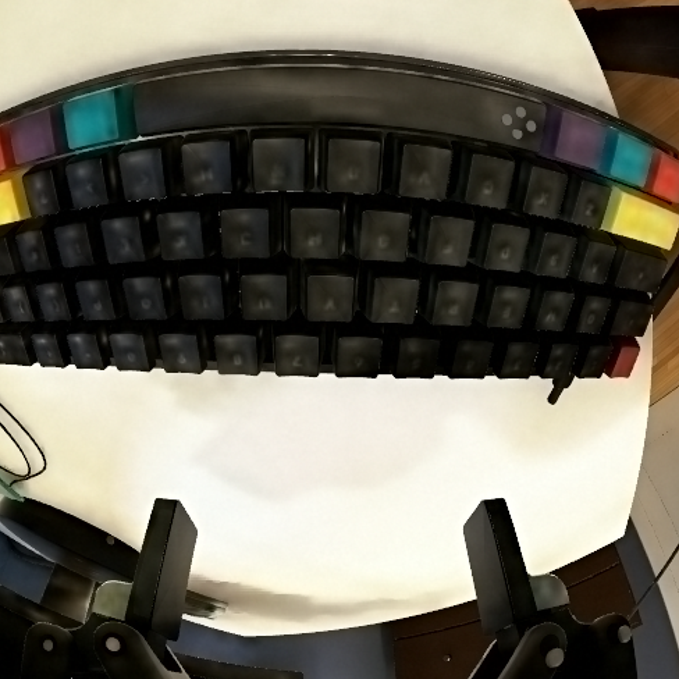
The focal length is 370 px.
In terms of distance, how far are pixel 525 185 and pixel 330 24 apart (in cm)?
7.7

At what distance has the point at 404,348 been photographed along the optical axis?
11.4cm

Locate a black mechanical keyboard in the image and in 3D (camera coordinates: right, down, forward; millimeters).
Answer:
(327, 166), at (-3, -44, 88)

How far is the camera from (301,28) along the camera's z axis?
0.087 metres

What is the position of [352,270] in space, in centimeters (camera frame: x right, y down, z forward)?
(0.4, -2.0, 10.5)

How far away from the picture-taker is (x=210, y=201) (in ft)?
0.315

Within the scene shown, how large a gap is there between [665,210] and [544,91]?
0.205 feet

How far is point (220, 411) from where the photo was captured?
0.178m

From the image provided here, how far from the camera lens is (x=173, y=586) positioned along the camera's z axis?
76 millimetres

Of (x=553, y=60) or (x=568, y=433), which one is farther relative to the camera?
(x=568, y=433)

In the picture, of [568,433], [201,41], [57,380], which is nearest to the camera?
[201,41]

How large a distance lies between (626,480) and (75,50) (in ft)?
1.569

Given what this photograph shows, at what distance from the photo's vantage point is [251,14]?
0.270 feet

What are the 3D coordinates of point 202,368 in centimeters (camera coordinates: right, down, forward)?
(-4.5, 0.9, 11.5)

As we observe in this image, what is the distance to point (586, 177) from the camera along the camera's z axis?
0.297 ft

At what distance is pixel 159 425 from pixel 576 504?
1.166 feet

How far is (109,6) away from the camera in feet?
0.232

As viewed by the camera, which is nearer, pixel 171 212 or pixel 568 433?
pixel 171 212
